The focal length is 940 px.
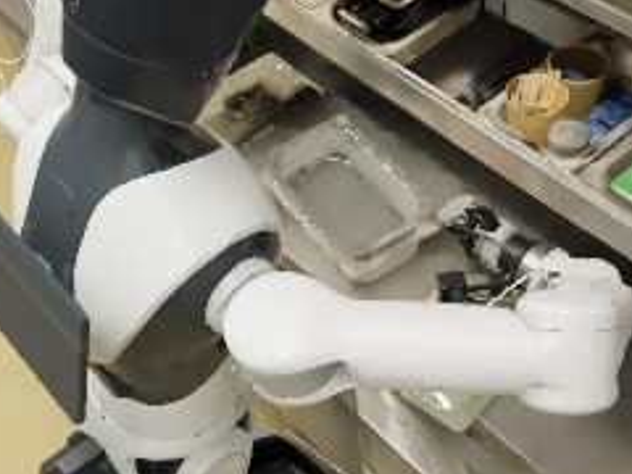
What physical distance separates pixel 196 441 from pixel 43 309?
1.268ft

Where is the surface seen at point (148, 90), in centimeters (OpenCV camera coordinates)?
(-16.1, -14.0, 90.3)

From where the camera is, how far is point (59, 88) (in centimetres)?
119.5

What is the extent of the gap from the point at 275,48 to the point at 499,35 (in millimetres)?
425

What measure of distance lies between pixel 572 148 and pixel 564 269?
0.518ft

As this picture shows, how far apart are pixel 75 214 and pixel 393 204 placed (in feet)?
2.05

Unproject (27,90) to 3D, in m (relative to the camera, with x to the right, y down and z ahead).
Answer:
(-0.367, -0.186, 1.194)

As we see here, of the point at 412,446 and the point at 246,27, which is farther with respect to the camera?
the point at 412,446

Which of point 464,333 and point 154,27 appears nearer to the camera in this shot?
point 154,27

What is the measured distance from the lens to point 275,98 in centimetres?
169.6

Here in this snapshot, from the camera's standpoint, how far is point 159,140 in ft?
3.18

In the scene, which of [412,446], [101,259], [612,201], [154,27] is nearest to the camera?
[154,27]

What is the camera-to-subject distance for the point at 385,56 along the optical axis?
1.40 meters

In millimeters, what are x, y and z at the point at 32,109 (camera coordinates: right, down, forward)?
(-358, -161, 1185)

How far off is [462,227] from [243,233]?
423 mm

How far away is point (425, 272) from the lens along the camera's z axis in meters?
1.45

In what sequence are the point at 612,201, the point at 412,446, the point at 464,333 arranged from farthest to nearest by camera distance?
1. the point at 412,446
2. the point at 612,201
3. the point at 464,333

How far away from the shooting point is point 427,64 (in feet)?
5.76

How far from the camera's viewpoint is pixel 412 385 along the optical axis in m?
0.94

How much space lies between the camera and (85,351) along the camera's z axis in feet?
3.15

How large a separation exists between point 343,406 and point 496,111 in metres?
0.73

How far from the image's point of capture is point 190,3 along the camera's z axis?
0.86 m

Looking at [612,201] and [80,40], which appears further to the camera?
[612,201]
